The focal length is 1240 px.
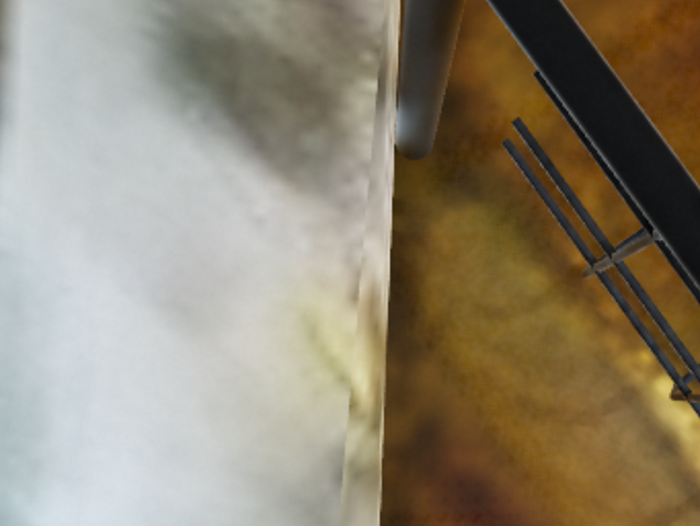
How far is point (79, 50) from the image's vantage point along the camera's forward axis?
108 mm

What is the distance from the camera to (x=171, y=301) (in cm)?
10.6

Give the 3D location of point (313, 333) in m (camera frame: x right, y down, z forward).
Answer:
(-0.003, 0.006, 0.107)

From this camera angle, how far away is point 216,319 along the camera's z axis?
0.107 meters

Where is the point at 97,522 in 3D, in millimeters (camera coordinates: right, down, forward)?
(-21, 22, 104)

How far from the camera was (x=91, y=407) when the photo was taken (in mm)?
105

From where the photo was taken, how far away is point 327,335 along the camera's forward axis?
0.353ft

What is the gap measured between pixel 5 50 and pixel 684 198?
6.4 centimetres

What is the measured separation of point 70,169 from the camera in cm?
10.7

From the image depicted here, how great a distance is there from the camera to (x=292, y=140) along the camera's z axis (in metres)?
0.109

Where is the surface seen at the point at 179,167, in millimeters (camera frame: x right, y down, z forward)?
(-15, -8, 108)

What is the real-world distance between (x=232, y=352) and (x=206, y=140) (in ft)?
0.060

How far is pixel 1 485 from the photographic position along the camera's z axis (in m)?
0.103

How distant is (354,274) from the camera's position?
10.8 cm
